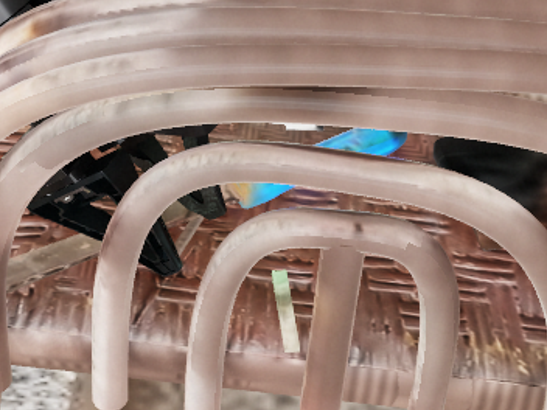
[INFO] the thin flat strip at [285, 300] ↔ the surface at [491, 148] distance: 16 centimeters.
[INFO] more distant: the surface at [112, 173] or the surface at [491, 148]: The surface at [491, 148].
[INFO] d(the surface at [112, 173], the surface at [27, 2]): 9 centimeters.
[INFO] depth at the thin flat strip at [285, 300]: 96 centimeters.
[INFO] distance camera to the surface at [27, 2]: 87 centimeters.
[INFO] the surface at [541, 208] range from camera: 100 centimeters.
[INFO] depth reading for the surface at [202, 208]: 95 centimeters.
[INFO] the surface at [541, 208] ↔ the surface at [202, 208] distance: 20 centimeters.
